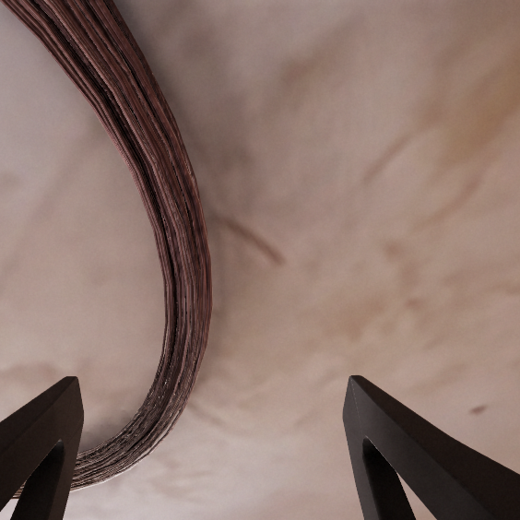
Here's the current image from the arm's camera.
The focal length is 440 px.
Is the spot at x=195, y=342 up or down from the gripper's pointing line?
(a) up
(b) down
(b)
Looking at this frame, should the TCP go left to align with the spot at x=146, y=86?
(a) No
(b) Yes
(b)
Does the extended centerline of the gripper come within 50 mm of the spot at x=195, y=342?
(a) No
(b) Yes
(b)
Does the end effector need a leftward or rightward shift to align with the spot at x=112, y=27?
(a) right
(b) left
(b)
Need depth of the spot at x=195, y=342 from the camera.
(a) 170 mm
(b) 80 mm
(a)
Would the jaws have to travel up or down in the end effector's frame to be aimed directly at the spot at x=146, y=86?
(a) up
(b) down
(a)
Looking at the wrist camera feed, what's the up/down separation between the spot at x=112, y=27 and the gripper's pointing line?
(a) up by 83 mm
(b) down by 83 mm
(a)
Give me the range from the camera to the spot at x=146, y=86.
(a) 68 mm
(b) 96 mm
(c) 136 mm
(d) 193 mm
(c)
